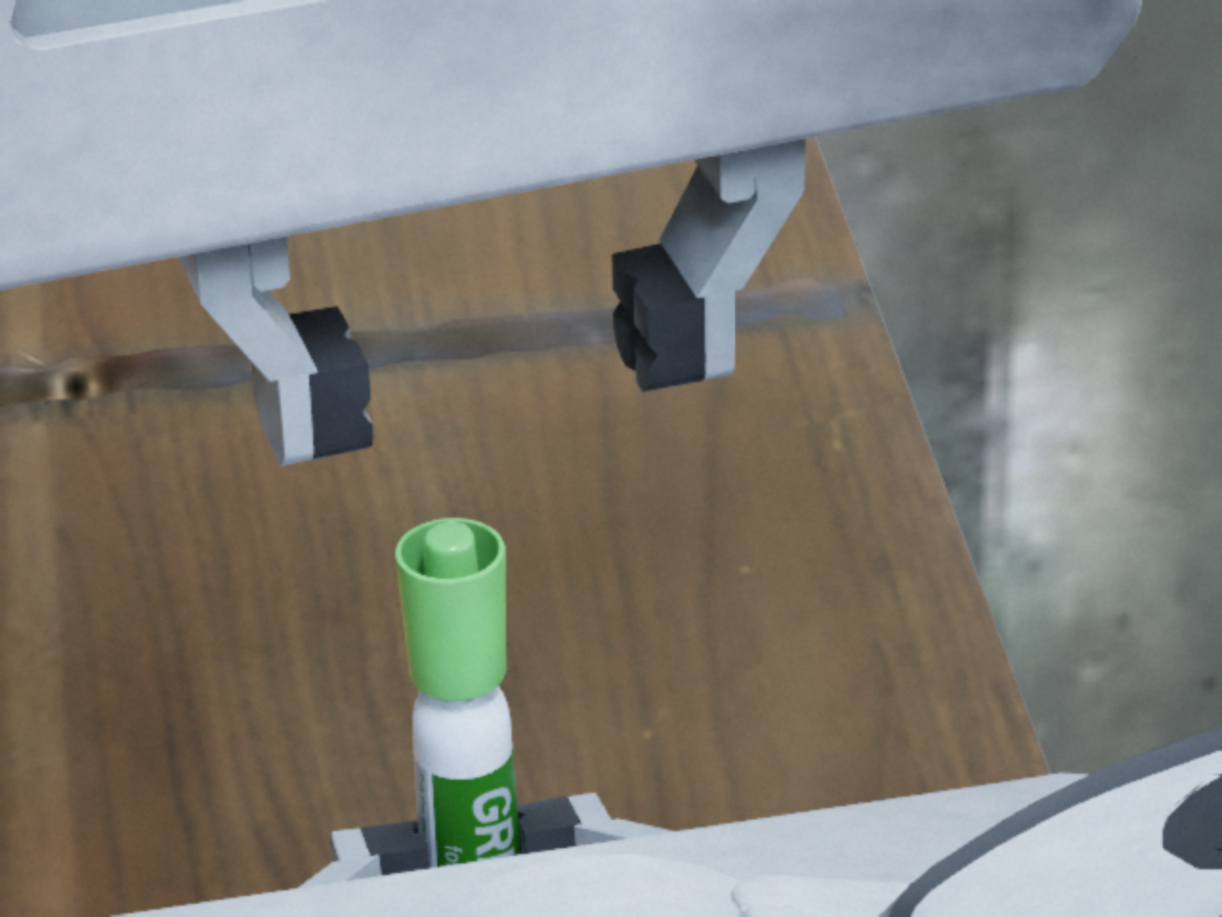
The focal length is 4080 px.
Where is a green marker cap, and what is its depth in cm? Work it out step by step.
Position in the image: (442, 595)
Opposite edges: (450, 518), (450, 701)
Size in pixels = 701 - 518 = 183 px
Actual size ~ 3.0 cm
Depth = focal length * actual size / size in pixels = 4080 * 3.0 / 183 = 66.9 cm
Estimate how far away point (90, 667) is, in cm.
93.4
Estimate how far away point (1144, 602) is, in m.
1.41
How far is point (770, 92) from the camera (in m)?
0.61
